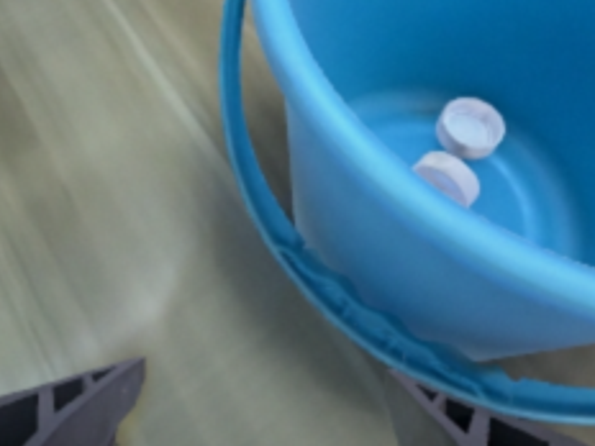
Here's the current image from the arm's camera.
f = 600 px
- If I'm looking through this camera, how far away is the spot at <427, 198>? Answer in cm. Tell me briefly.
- The spot at <427, 198> is at a depth of 13.2 cm.
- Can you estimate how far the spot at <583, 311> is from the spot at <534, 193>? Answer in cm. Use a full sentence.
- Between the spot at <534, 193> and the spot at <583, 311>, the distance is 22.1 cm.
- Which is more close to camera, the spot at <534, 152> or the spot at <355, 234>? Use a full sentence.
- Comparing the spot at <534, 152> with the spot at <355, 234>, the nearer to the camera is the spot at <355, 234>.
